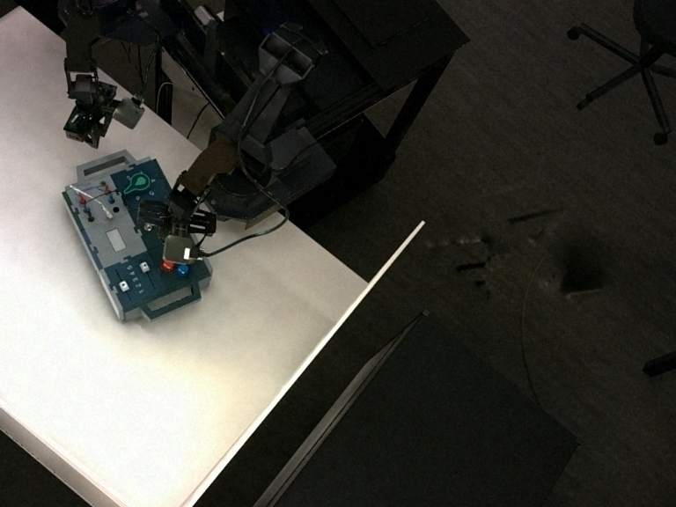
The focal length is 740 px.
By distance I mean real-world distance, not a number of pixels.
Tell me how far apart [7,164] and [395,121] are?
1.16 meters

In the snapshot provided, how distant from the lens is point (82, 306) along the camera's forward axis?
162.5 centimetres

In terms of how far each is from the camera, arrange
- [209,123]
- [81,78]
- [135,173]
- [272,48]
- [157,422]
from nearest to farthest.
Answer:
1. [272,48]
2. [81,78]
3. [157,422]
4. [135,173]
5. [209,123]

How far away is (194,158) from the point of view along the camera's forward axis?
5.956 ft

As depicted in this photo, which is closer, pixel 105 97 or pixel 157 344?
pixel 105 97

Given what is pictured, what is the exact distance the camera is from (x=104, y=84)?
155.3 cm

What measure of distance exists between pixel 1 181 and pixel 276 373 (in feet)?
2.50

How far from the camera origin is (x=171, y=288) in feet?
5.26

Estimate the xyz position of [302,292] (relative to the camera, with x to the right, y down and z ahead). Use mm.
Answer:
(-84, 93, 1753)

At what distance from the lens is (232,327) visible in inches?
66.29

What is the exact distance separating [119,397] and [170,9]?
928mm

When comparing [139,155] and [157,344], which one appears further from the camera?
[139,155]

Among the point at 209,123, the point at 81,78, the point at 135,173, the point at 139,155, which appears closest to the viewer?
the point at 81,78

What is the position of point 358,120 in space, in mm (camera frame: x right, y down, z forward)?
(64, -410, 2277)

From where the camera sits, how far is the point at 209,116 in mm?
1996

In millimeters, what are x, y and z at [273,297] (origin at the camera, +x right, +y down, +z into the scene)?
(-151, 102, 1732)

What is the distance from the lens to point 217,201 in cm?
166.8

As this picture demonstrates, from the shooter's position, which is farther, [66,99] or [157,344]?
[66,99]

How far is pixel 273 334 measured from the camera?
5.575 ft

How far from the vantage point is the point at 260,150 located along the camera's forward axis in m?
1.54

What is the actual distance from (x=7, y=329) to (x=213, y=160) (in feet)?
2.06

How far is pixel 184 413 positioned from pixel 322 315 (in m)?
0.39

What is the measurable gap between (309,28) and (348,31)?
4.73 inches
